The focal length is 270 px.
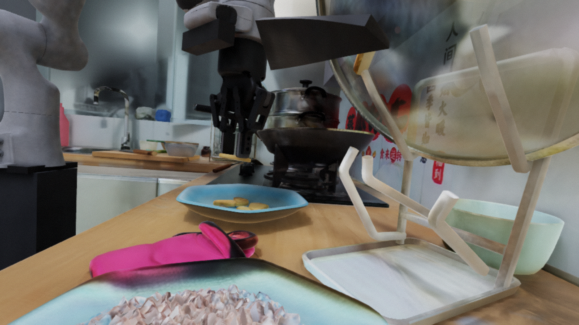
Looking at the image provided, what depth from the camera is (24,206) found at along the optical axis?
690 mm

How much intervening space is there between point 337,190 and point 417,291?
1.538ft

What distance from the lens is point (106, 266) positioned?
0.721 ft

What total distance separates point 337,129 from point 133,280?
47.9 centimetres

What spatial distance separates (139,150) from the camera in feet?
4.082

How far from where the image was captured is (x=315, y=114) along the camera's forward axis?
3.184 feet

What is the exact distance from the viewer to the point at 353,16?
23.0cm

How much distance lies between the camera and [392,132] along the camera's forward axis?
30.8 cm

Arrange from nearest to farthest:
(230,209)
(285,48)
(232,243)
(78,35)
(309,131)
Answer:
(232,243)
(285,48)
(230,209)
(309,131)
(78,35)

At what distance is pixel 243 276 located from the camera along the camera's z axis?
0.691 ft

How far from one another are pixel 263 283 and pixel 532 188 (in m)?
0.233

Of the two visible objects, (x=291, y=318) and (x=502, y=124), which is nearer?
(x=291, y=318)

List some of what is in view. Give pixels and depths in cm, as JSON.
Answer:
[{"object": "large light blue plate", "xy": [204, 205], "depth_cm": 35.6}]

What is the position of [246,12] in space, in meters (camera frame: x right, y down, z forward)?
(-0.059, -0.208, 0.371)

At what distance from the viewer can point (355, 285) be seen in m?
0.238

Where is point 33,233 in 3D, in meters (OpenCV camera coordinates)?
(-0.663, 0.185, 0.696)

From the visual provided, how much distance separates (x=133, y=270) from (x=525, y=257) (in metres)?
0.361

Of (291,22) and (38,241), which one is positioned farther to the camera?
(38,241)
